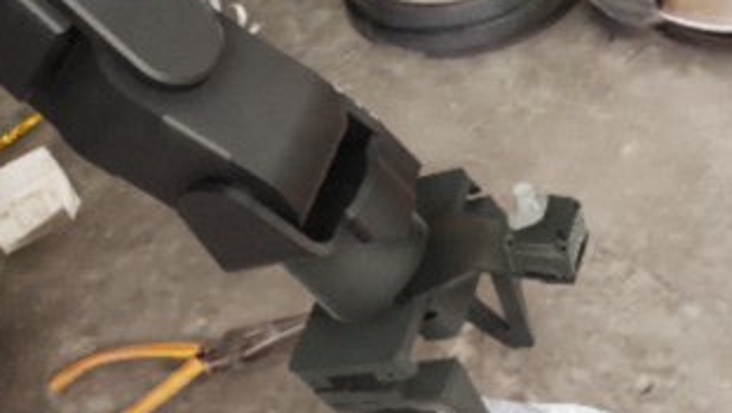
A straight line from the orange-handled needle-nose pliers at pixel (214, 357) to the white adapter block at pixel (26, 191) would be 6.8 in long.
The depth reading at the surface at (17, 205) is 31.1 in.
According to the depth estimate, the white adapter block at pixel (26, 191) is 31.3 in from the camera.
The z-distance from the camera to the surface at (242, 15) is 35.1 in.
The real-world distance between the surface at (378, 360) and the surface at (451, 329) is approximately 1.5 in.
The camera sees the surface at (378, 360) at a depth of 21.7 in.
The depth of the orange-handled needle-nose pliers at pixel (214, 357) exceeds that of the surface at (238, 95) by 7.3 in.
